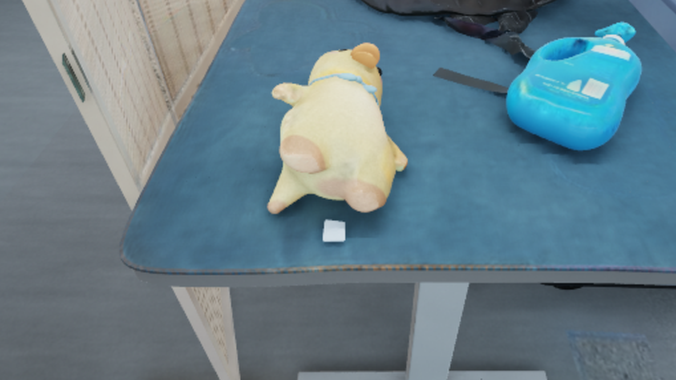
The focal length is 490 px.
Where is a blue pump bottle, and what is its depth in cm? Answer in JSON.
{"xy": [586, 116], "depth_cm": 54.3}
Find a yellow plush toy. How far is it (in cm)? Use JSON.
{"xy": [335, 129], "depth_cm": 44.0}
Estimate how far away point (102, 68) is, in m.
0.566
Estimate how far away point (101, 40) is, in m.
0.585
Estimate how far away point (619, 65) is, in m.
0.622
